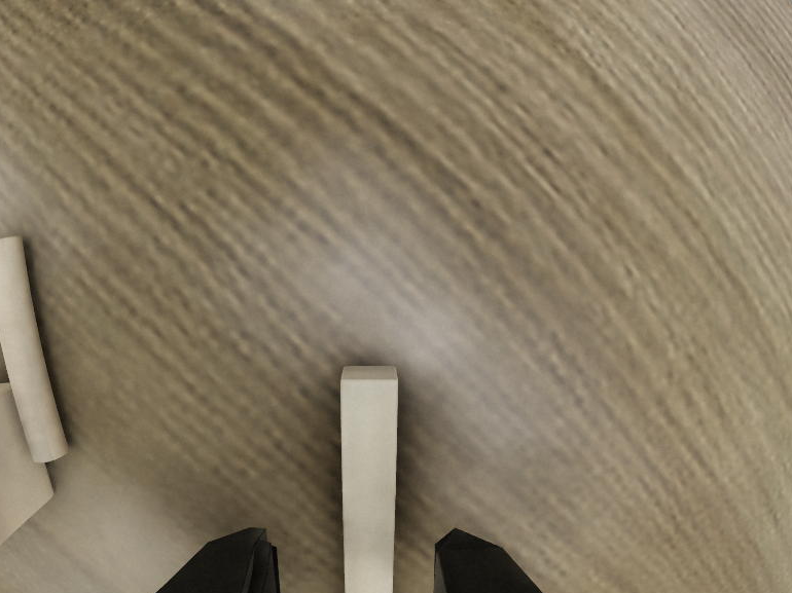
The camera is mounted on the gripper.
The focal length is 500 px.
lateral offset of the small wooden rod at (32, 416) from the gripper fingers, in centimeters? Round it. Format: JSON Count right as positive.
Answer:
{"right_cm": -7}
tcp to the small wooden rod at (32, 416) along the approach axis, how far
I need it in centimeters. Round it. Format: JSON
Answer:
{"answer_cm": 1}
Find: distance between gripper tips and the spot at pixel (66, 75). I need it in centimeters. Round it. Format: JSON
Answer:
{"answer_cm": 12}
